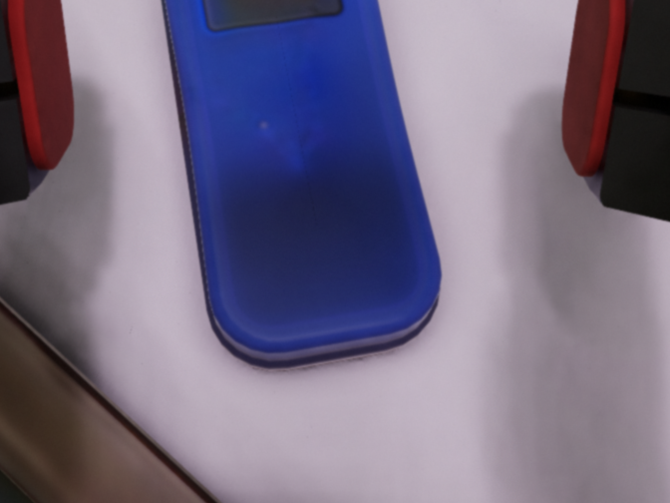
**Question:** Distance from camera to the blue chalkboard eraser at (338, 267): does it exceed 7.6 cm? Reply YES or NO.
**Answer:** YES

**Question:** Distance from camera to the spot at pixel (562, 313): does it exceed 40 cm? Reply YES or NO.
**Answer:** NO

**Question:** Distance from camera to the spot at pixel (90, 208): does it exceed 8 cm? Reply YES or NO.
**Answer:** YES

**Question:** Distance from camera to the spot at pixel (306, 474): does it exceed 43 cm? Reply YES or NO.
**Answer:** NO

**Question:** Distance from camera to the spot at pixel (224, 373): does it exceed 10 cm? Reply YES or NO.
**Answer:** YES

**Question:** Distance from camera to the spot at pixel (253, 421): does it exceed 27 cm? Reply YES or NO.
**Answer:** NO

